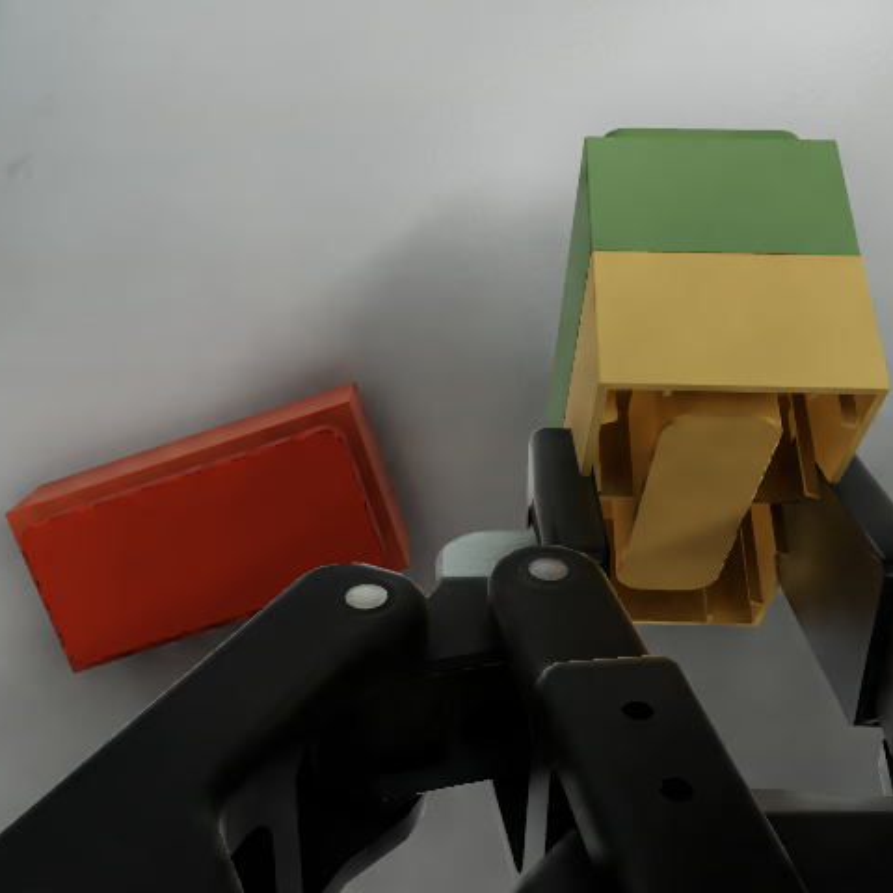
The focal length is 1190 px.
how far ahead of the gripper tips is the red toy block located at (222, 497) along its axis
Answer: 0.029 meters
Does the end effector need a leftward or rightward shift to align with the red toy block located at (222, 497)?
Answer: left
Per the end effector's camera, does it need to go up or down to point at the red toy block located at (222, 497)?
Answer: down
